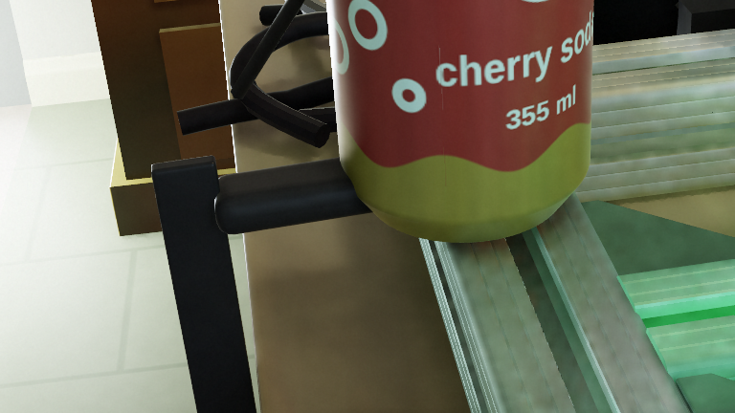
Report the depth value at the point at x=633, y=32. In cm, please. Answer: I'd estimate 50.3 cm.
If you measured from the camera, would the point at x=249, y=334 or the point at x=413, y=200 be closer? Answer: Pretty sure it's the point at x=413, y=200.
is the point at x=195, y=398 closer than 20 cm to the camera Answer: no
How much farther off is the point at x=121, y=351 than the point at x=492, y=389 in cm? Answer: 145.4 cm farther.
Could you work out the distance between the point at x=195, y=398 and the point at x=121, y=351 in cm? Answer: Roughly 141.0 cm.
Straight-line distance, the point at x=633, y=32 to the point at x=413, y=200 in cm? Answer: Somewhere around 21.5 cm.
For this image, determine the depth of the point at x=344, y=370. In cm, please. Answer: About 35.4 cm from the camera.
